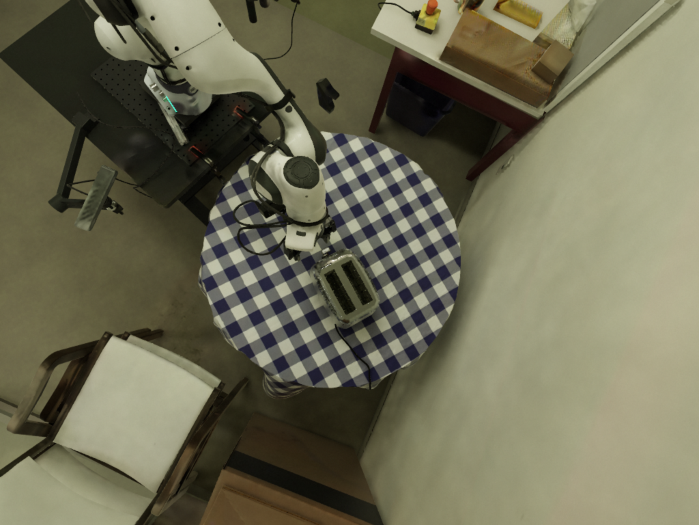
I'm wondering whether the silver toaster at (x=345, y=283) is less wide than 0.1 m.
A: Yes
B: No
B: No
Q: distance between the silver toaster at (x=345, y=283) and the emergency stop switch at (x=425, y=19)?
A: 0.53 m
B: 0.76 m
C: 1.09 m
C: 1.09 m
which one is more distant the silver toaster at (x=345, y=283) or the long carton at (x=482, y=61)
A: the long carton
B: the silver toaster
A: the long carton
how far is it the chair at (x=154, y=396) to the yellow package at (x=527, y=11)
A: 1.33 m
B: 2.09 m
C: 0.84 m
B: 2.09 m
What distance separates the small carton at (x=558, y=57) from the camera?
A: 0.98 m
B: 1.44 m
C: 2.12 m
B: 1.44 m
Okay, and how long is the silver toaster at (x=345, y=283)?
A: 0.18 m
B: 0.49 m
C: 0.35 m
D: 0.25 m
D: 0.25 m
